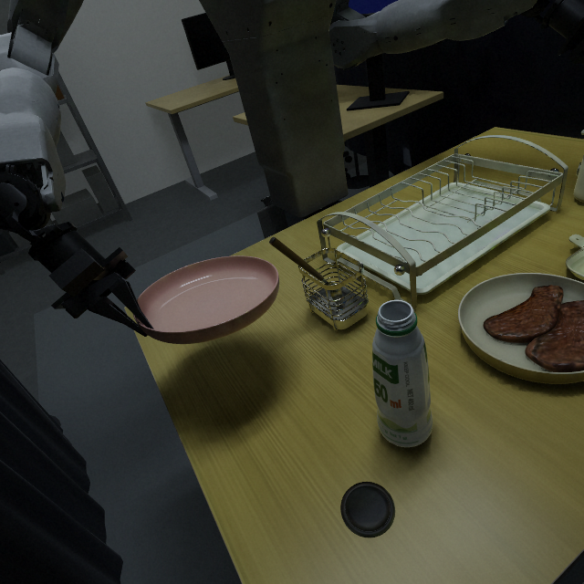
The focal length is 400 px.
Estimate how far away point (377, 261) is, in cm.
80.0
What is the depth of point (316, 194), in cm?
105.2
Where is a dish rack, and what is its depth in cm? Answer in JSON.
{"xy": [547, 175], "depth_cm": 80.2}
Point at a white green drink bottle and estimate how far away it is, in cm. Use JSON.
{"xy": [411, 362], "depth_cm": 41.3}
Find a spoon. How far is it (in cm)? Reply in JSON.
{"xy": [301, 264], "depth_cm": 64.3}
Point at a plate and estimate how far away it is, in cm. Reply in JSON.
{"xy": [478, 303], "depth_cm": 65.4}
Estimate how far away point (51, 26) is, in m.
0.743
